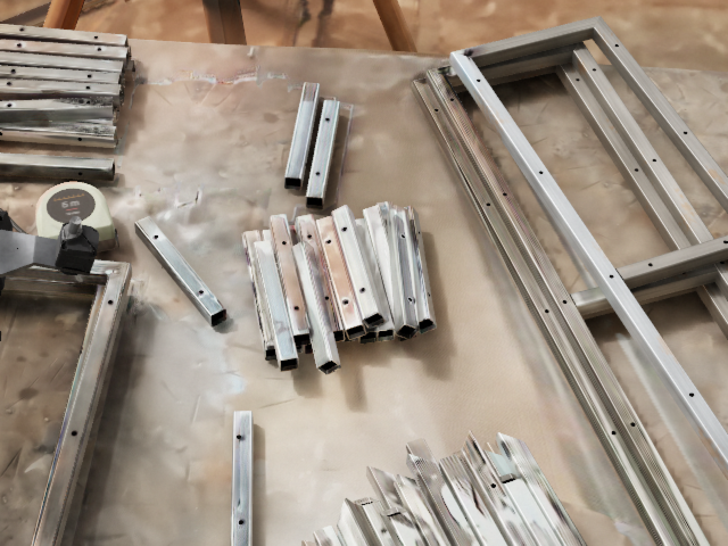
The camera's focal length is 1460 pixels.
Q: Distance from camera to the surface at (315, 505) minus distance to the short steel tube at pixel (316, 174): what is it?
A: -20.9 cm
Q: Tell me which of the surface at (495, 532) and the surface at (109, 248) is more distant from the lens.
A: the surface at (109, 248)
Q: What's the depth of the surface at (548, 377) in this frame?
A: 118.0 cm
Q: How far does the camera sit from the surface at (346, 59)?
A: 142.8 cm
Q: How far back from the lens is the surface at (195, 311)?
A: 121.4 cm
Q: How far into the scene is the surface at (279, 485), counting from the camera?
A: 110.4 cm
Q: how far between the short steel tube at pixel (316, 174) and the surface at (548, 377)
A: 28.5 cm
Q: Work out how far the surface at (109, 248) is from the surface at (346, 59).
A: 32.7 cm
